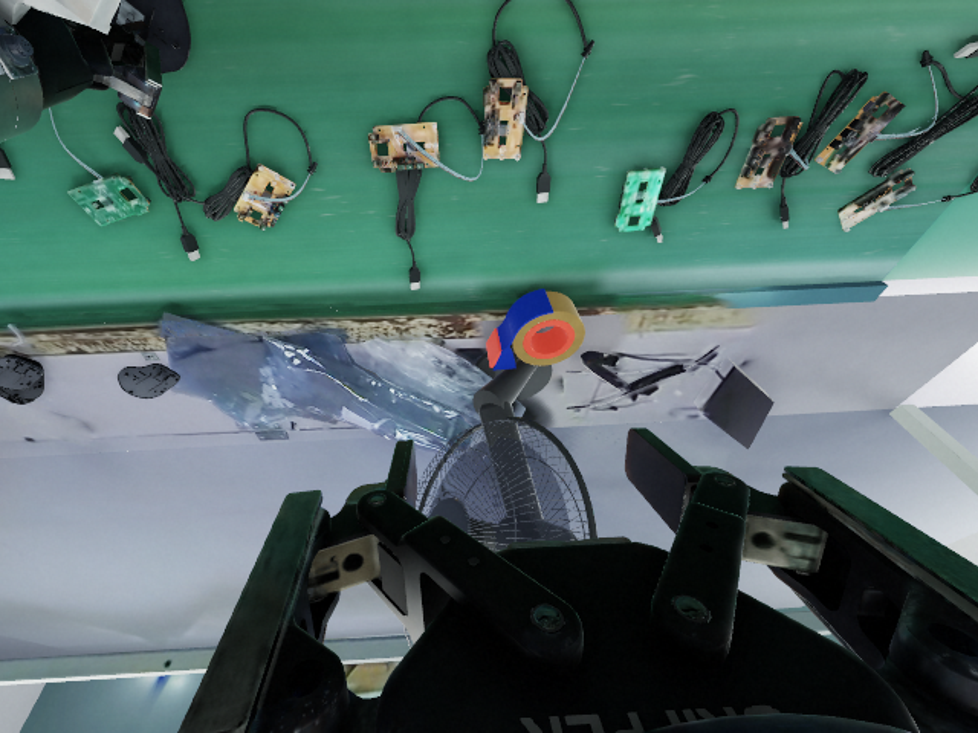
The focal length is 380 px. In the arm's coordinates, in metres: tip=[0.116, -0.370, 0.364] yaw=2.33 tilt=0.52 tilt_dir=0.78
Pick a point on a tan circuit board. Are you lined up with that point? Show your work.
Tan circuit board: pixel (278, 193)
Spot straight below the gripper: (458, 158)
Gap right in the image ≈ -0.215 m
Gap up in the image ≈ -0.026 m
Image right, in the arm's axes = (cos(yaw), sin(yaw)) = (cos(2.33), sin(2.33)) = (-0.688, 0.725)
Image up, in the arm's axes = (-sin(yaw), cos(yaw)) = (-0.725, -0.688)
Move = gap right × image right + gap up × image up = -0.215 × (-0.688, 0.725) + (-0.026) × (-0.725, -0.688) = (0.167, -0.138) m
Target = tip + move = (0.116, -0.370) + (0.167, -0.138) = (0.283, -0.508) m
Length of the move = √(0.167² + (-0.138)²) = 0.217 m
Lined up (within 0.02 m)? 0.217 ≥ 0.02, so no
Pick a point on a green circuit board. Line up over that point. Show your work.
Green circuit board: pixel (644, 206)
Spot straight below the gripper: (458, 158)
Gap right in the image ≈ 0.232 m
Gap up in the image ≈ -0.062 m
Image right, in the arm's axes = (cos(yaw), sin(yaw)) = (cos(2.33), sin(2.33)) = (-0.688, 0.725)
Image up, in the arm's axes = (-sin(yaw), cos(yaw)) = (-0.725, -0.688)
Move = gap right × image right + gap up × image up = 0.232 × (-0.688, 0.725) + (-0.062) × (-0.725, -0.688) = (-0.115, 0.211) m
Target = tip + move = (0.116, -0.370) + (-0.115, 0.211) = (0.001, -0.159) m
Length of the move = √((-0.115)² + 0.211²) = 0.240 m
Lined up to begin with (within 0.02 m)? 0.240 ≥ 0.02, so no
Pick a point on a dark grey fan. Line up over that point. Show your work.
Dark grey fan: pixel (526, 500)
Spot straight below the gripper: (458, 158)
Gap right in the image ≈ 0.059 m
Gap up in the image ≈ -0.299 m
Image right, in the arm's axes = (cos(yaw), sin(yaw)) = (cos(2.33), sin(2.33)) = (-0.688, 0.725)
Image up, in the arm's axes = (-sin(yaw), cos(yaw)) = (-0.725, -0.688)
Move = gap right × image right + gap up × image up = 0.059 × (-0.688, 0.725) + (-0.299) × (-0.725, -0.688) = (0.176, 0.248) m
Target = tip + move = (0.116, -0.370) + (0.176, 0.248) = (0.292, -0.122) m
Length of the move = √(0.176² + 0.248²) = 0.304 m
Lined up to begin with (within 0.02 m)? 0.304 ≥ 0.02, so no
